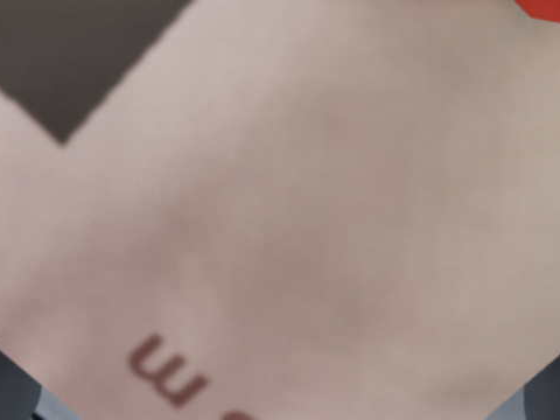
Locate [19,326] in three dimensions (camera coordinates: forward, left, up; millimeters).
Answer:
(115, 36, -16)

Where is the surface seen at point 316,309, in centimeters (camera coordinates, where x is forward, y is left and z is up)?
(11.5, -0.5, -1.4)

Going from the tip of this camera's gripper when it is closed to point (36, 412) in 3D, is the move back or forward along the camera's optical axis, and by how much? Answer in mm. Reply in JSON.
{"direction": "forward", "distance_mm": 23}

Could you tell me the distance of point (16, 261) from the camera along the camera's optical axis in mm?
112

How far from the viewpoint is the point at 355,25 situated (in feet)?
0.341

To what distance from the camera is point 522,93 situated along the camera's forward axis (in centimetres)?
10.7

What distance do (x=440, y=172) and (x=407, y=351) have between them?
0.026m

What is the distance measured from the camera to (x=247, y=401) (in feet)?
0.389

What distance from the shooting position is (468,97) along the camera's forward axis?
0.107 m

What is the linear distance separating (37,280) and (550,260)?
69 millimetres

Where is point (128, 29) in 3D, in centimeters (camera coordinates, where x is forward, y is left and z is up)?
(10.4, 1.9, 2.3)

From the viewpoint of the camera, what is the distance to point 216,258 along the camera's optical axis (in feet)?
0.369

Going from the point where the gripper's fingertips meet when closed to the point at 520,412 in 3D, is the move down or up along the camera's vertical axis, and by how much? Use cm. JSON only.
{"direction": "down", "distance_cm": 1.9}

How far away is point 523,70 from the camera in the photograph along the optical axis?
106 mm

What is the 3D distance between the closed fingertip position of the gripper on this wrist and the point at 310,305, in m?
0.038

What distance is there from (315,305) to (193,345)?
0.059 feet

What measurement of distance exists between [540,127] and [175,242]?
0.164 ft

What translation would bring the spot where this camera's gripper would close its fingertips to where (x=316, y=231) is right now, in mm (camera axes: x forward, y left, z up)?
(-40, -5, 20)

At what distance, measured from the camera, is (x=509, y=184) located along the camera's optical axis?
0.110 metres

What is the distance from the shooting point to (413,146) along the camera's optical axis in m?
0.108

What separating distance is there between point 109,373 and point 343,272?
0.119 ft
